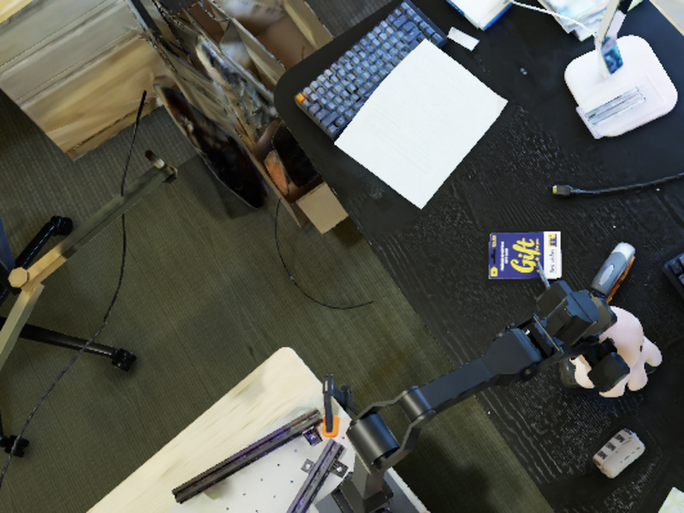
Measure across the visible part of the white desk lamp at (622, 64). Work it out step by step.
Actual span ≈ 17.8 cm
Opposite edges: (569, 90), (652, 50)
Apparent span = √((652 − 569)² + (90 − 50)²) = 92 px
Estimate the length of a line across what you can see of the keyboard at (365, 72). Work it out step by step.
Actual span ≈ 31.9 cm
Opposite edges: (312, 120), (428, 18)
Apparent span = √((428 − 312)² + (120 − 18)²) = 154 px
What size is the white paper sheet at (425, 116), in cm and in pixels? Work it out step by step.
Actual span ≈ 28.3 cm
Opposite edges: (379, 177), (463, 68)
Apparent span = √((463 − 379)² + (177 − 68)²) = 138 px
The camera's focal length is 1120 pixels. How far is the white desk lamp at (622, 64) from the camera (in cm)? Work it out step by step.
Depth = focal length × actual span / apparent span = 1120 × 17.8 / 92 = 216.7 cm
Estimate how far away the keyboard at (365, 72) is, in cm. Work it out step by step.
Depth = focal length × actual span / apparent span = 1120 × 31.9 / 154 = 232.0 cm
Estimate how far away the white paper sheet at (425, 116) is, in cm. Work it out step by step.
Depth = focal length × actual span / apparent span = 1120 × 28.3 / 138 = 229.7 cm
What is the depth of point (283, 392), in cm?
210.1
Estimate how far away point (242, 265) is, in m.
3.038
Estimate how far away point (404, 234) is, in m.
2.183
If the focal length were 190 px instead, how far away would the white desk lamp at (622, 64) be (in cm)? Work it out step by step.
Depth = focal length × actual span / apparent span = 190 × 17.8 / 92 = 36.8 cm
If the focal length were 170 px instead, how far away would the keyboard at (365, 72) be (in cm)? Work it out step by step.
Depth = focal length × actual span / apparent span = 170 × 31.9 / 154 = 35.2 cm
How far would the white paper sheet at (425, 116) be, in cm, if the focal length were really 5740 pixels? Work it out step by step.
Depth = focal length × actual span / apparent span = 5740 × 28.3 / 138 = 1177.1 cm
